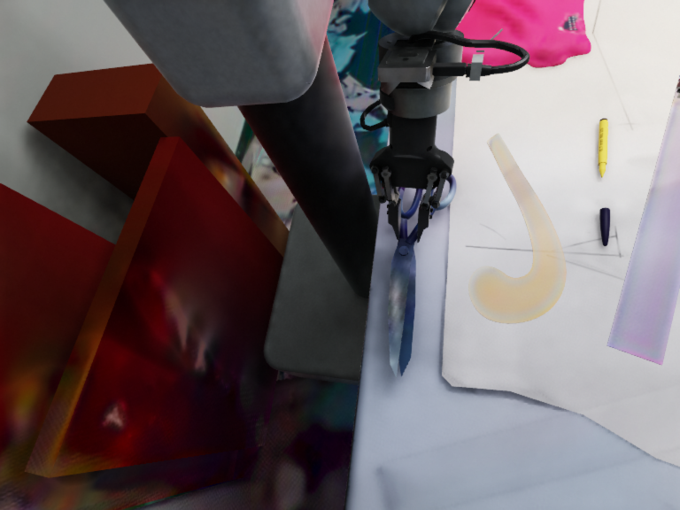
1. Please report the distance between the lens and the yellow marker at pixel (x=603, y=145). Measure in inches. Round it.
20 in
2. What depth does the camera see the tan curved ruler at pixel (x=550, y=266) at in inches? Round it.
18 in
3. What's the distance from my viewpoint to the white pattern paper sheet at pixel (x=565, y=179) in inches? Round it.
20 in
4. At what distance from the camera does the surface at (x=332, y=232) appear in inches? Round it.
27 in
5. the depth at the surface at (x=605, y=64) in inches? Round it.
22 in
